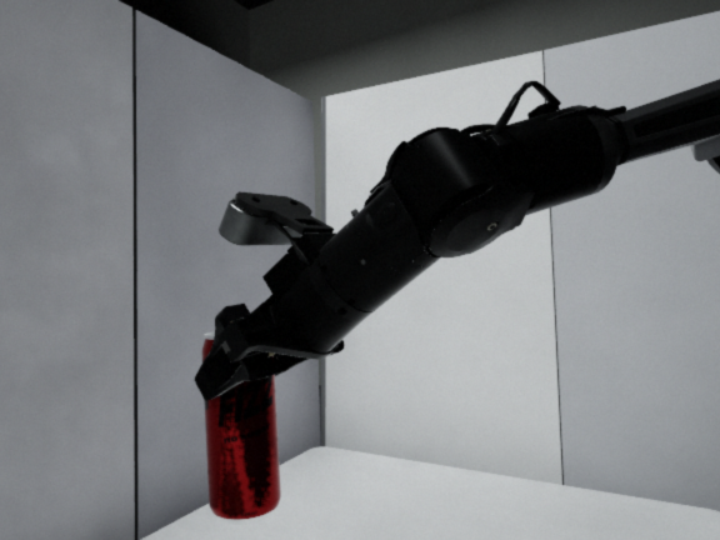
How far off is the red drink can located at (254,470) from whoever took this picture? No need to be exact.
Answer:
It's roughly 0.39 metres from the lens.
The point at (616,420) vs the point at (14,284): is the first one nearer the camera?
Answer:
no
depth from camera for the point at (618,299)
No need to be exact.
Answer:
It's roughly 0.78 metres from the lens.
